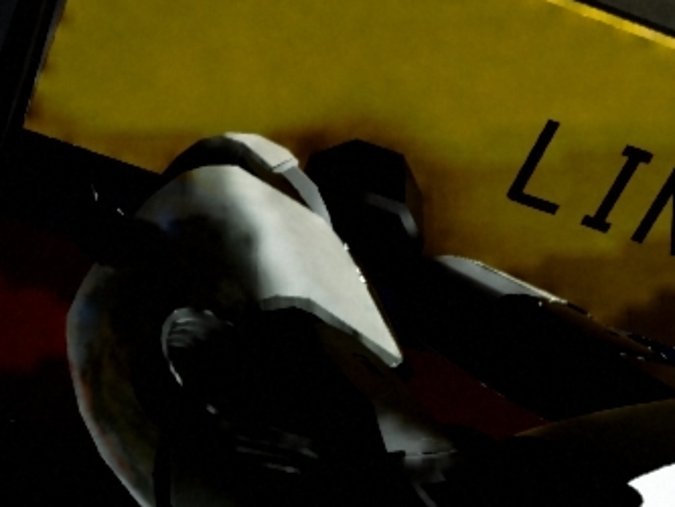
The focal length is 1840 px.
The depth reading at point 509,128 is 321 millimeters.
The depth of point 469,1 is 306 millimeters.
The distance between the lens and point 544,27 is 309 millimeters.
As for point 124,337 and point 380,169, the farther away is point 380,169.
